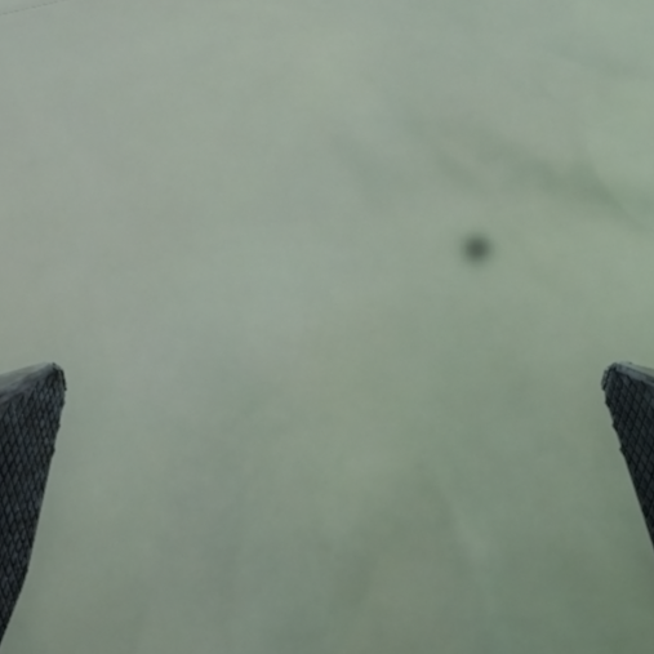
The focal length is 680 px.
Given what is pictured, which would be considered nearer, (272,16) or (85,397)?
(85,397)

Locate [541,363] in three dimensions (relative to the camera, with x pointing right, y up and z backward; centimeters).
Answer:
(5.1, -0.9, -16.2)

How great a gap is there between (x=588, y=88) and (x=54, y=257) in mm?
175

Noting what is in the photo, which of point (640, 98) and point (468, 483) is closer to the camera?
point (468, 483)

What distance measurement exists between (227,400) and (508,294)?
0.249 ft

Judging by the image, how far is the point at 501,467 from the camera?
0.15m

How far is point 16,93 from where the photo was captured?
21.4cm

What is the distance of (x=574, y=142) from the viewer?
20.9 cm

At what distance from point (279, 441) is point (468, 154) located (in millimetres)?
109

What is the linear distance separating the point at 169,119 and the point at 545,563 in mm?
163

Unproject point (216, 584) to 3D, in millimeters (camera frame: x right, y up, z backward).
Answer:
(-21, -50, -129)

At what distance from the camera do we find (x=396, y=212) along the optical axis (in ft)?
0.62

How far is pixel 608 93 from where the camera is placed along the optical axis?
223 millimetres

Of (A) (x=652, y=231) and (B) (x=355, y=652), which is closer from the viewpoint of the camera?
(B) (x=355, y=652)

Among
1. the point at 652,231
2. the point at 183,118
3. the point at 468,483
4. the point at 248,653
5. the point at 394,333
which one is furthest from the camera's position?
the point at 183,118

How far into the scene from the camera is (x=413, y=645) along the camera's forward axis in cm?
12.5

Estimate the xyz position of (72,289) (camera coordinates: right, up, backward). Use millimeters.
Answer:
(-65, 10, -169)

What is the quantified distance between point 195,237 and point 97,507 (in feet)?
0.25

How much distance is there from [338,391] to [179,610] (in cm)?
5.7

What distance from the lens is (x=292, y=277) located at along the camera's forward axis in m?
0.17

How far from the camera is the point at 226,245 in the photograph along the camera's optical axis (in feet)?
0.59

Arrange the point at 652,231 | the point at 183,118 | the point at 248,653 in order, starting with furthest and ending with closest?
the point at 183,118 → the point at 652,231 → the point at 248,653

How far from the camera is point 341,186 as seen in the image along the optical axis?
19.4 cm
